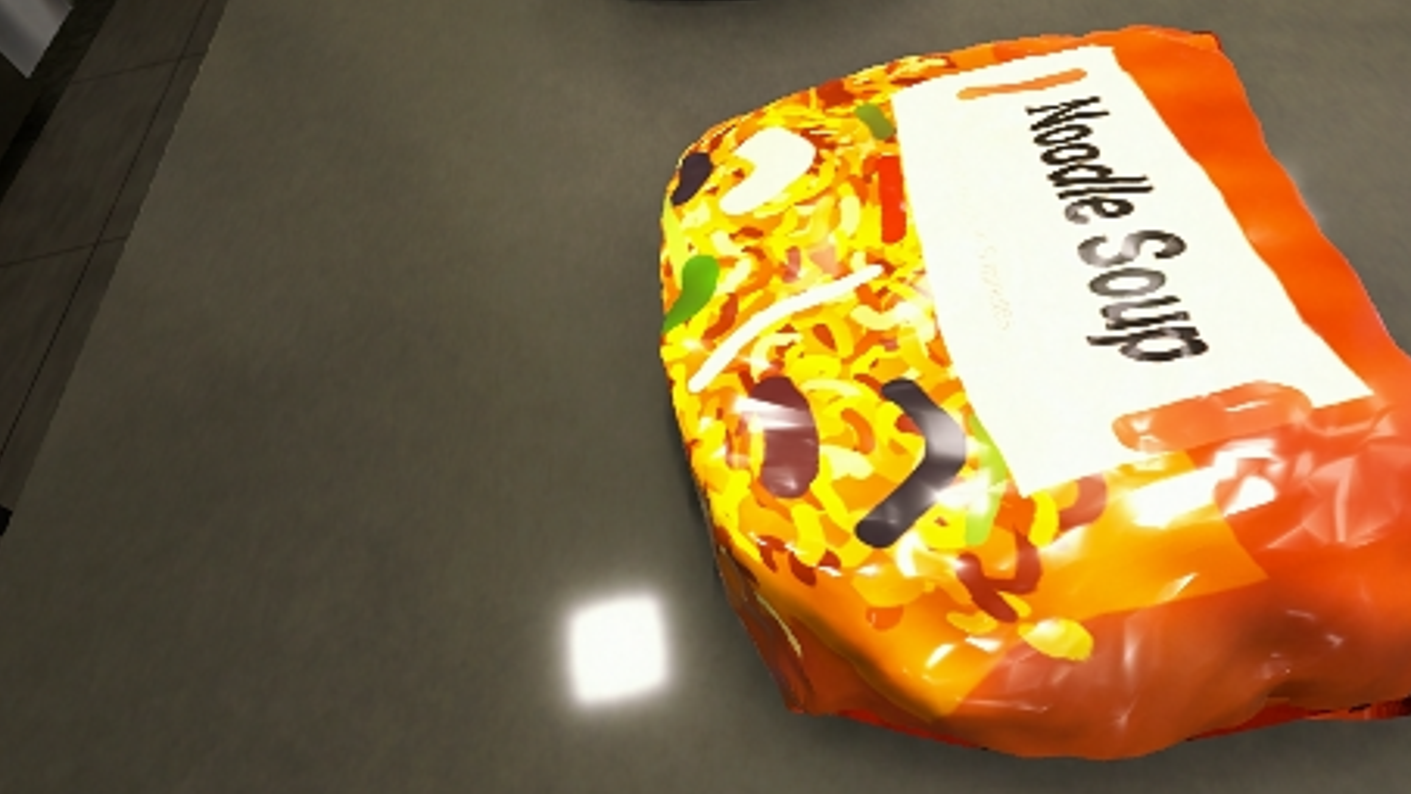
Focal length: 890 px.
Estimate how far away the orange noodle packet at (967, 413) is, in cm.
15.2
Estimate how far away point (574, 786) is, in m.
0.160
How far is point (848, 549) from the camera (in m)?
0.146
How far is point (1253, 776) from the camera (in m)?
0.147
